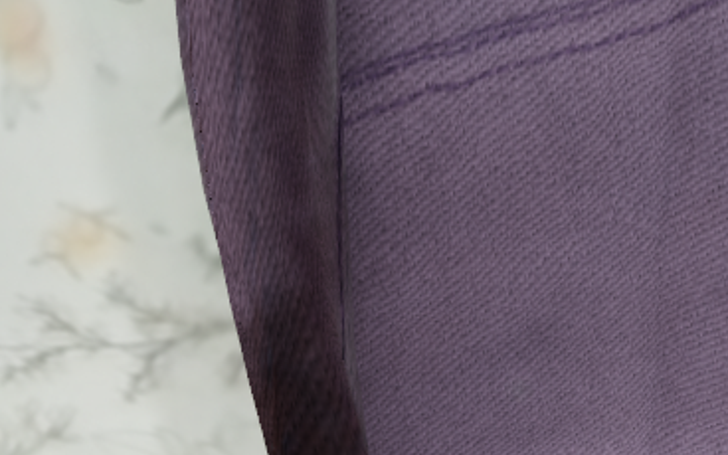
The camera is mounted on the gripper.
Can you tell if the point at x=604, y=32 is more than 20 centimeters away from the camera? Yes or no?
no
Looking at this photo, is the point at x=149, y=196 or the point at x=604, y=8 farther from where the picture was taken?
point at x=149, y=196
What's the distance to the point at x=256, y=364 from the camera position? In centimeters, please. Digits only.
7.8
